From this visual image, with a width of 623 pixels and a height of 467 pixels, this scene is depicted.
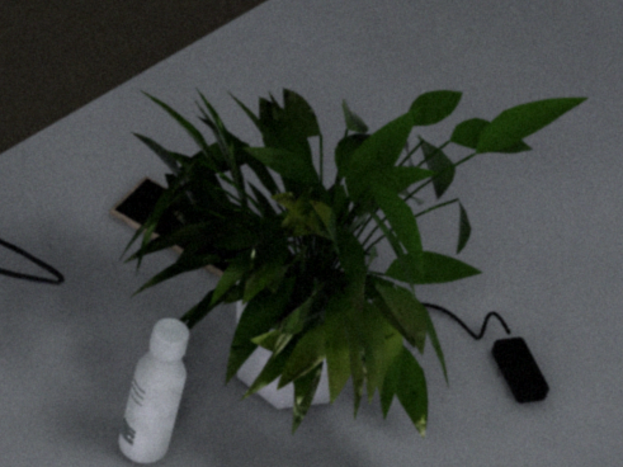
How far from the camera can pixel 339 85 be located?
352.2cm

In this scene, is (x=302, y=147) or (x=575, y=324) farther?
(x=575, y=324)

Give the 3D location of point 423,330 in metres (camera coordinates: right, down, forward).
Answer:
(0.103, 0.090, 2.892)

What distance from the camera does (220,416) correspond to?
312.3 centimetres

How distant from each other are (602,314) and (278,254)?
0.53m

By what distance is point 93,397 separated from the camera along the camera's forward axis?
3107 mm

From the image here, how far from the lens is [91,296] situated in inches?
126.25

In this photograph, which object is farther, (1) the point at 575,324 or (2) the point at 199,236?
(1) the point at 575,324

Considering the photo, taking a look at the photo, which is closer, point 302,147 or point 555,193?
point 302,147

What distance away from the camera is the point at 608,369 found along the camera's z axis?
3.29 meters

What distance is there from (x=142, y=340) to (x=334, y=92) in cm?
47.3

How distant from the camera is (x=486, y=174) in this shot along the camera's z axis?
3466mm

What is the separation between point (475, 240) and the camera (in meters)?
3.38

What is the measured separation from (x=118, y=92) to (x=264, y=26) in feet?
0.72

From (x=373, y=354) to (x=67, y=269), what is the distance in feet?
1.43

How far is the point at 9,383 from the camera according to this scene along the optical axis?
309.7 cm

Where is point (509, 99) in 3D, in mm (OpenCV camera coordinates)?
(225, -152, 3565)
